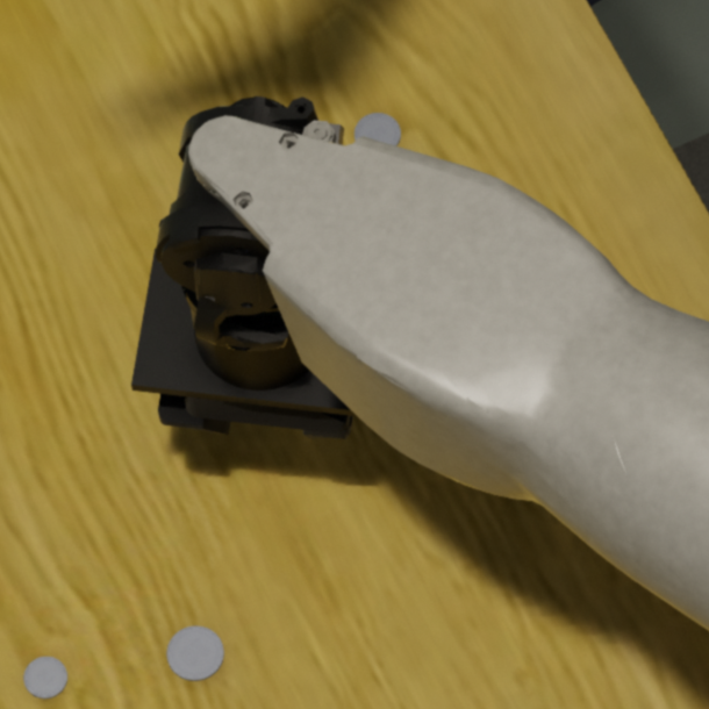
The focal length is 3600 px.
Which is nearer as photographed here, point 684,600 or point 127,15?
point 684,600

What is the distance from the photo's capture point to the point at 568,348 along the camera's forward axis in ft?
4.361

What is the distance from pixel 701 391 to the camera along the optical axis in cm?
130.4

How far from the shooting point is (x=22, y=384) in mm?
1663

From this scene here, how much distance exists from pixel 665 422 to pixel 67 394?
1.424ft

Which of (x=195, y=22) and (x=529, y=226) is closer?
(x=529, y=226)

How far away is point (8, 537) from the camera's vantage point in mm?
1633

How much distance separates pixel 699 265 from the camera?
1.681 metres

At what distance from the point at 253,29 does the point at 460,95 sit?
106 millimetres

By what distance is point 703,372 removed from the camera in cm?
131.0

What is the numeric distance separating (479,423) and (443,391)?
0.018 m

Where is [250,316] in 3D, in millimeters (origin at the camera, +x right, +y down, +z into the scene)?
(-43, -15, 1472)

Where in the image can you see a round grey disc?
(199,649)

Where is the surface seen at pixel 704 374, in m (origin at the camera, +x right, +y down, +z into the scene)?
(0.127, 0.007, 1.309)

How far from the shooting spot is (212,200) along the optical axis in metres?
1.397

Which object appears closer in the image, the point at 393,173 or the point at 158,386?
the point at 393,173

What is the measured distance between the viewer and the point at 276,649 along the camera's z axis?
160.8 cm

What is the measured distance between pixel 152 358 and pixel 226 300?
118mm
